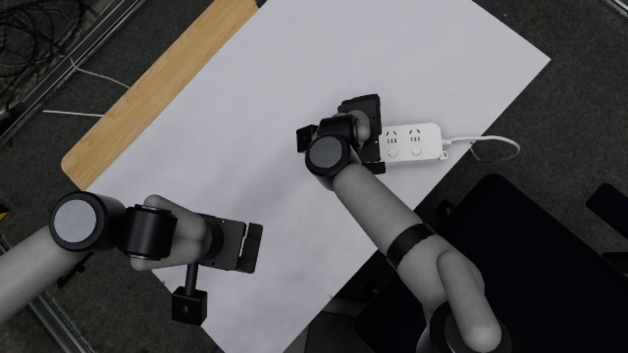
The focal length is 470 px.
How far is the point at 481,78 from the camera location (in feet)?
2.900

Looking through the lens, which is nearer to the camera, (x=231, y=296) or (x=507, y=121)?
(x=231, y=296)

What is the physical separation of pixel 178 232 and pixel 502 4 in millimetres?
1465

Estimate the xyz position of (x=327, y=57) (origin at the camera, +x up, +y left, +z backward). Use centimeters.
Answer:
(23.5, -2.6, -93.0)

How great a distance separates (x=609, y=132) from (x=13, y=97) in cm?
209.3

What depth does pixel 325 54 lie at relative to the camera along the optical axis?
0.932 m

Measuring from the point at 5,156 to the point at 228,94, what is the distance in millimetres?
1259

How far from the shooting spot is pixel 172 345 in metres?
1.550

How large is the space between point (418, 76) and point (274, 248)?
42.6 cm

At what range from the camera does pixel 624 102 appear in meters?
1.494

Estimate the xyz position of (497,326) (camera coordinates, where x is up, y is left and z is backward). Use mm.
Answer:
(-135, -165, -424)

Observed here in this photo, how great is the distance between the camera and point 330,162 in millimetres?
599

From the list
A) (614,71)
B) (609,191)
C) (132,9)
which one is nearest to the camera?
(609,191)

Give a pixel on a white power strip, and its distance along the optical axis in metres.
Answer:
[406,146], 0.851 metres

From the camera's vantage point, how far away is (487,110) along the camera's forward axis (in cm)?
87.3

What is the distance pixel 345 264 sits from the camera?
86.0 centimetres

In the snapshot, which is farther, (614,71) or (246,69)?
(614,71)

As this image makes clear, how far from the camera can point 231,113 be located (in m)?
0.935
